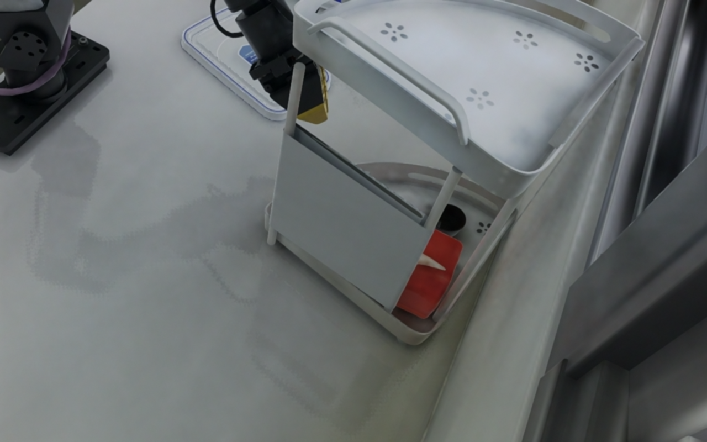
Question: Could you check if point (528, 207) is closer to the camera than 30 centimeters?
Answer: Nope.

Question: What's the distance from my viewpoint to the white corner shelf located at (461, 58)?
Answer: Its depth is about 58 centimeters.

Question: I'm trying to figure out if point (119, 177) or point (615, 414) is closer to the camera. Which?
Answer: The nearer one is point (615, 414).

Question: From the camera's point of view, is point (37, 175) or point (445, 199) farther away?
Answer: Point (37, 175) is the farther one.

Question: What's the camera's distance to point (121, 441)?
Answer: Maybe 63 centimeters.

Question: quick q: point (492, 363) under 26 centimeters from the cam?
Answer: Nope.

Question: dist point (121, 441) to the white corner shelf located at (461, 58)?
Answer: About 47 centimeters, straight-line.

